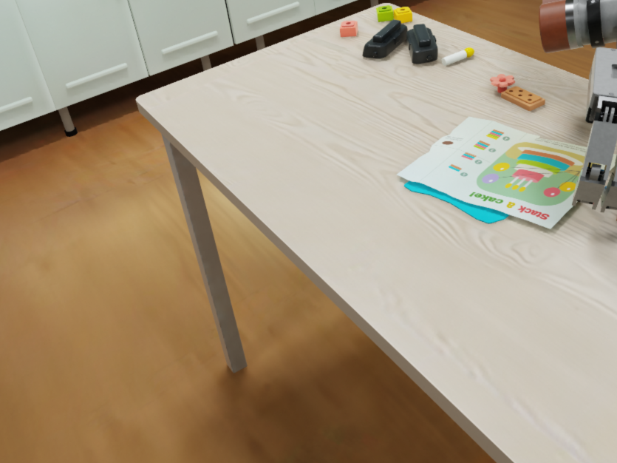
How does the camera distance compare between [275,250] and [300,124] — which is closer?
[300,124]

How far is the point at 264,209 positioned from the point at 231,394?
829 mm

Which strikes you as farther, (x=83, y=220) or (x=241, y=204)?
(x=83, y=220)

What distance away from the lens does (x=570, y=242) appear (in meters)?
0.889

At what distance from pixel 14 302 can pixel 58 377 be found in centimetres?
38.4

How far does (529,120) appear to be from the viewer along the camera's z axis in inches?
44.16

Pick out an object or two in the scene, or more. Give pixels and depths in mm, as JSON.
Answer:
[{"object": "instruction booklet", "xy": [479, 162], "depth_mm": 1041}, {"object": "flat rectangular block", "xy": [525, 98], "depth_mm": 1150}]

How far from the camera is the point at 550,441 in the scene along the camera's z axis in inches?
26.62

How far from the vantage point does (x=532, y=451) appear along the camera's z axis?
26.40 inches

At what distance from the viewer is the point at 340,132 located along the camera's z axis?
1168 mm

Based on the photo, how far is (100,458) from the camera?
1.628m

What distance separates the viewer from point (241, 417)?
1674 millimetres

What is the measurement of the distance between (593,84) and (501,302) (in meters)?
0.262

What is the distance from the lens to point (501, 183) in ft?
3.257

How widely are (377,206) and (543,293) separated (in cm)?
26.1

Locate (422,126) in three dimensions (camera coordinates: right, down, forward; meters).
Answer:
(0.178, -0.165, 1.151)

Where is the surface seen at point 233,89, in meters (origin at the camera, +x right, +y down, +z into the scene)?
(-0.139, -0.261, 1.343)

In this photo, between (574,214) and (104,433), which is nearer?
(574,214)
